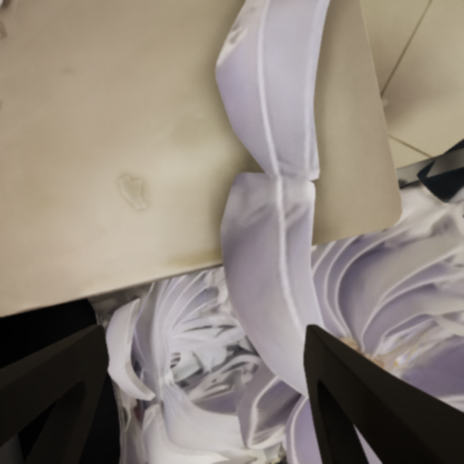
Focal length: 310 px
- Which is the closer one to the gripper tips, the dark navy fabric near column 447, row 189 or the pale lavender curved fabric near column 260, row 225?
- the pale lavender curved fabric
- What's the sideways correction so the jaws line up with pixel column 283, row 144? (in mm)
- right by 30 millimeters
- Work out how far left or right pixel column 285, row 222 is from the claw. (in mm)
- right by 31 millimeters
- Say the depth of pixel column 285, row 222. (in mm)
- 133 millimeters
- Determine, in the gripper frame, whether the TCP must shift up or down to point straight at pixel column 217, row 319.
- down
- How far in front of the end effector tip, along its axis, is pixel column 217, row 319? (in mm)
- 230 millimeters
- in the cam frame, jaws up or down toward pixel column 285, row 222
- up
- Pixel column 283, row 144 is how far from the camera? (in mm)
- 139 millimeters
